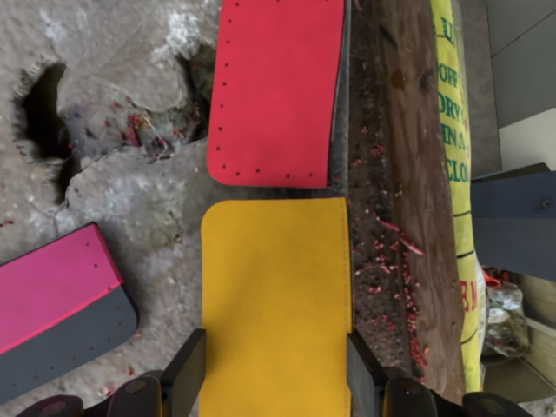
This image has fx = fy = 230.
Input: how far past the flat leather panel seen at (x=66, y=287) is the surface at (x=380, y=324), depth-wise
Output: 1.4 inches
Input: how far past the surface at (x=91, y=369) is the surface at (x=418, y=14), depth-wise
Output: 1.5 inches
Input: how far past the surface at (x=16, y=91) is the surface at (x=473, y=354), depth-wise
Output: 1.8 inches
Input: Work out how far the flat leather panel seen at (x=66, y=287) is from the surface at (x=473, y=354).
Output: 11.2 inches
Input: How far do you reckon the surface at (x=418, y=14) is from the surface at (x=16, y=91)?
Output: 10.7 inches
